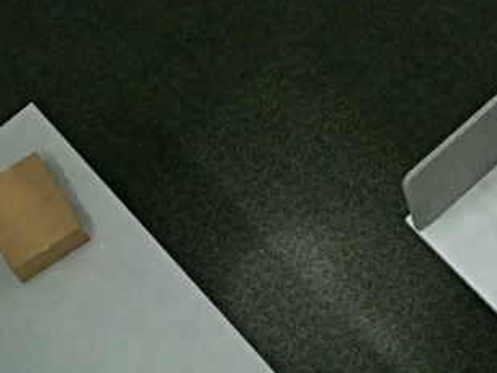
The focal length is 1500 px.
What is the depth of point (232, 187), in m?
4.617
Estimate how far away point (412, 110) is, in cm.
463.7
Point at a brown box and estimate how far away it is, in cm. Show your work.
Location: (12, 214)
Endpoints: (1, 172), (55, 261)
Size in the image = sqrt((55 - 1)^2 + (261 - 172)^2) = 104 px
Actual size: about 27.4 cm
Depth = focal length * actual size / size in the image = 1500 * 27.4 / 104 = 395.2 cm
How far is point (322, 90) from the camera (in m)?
4.725
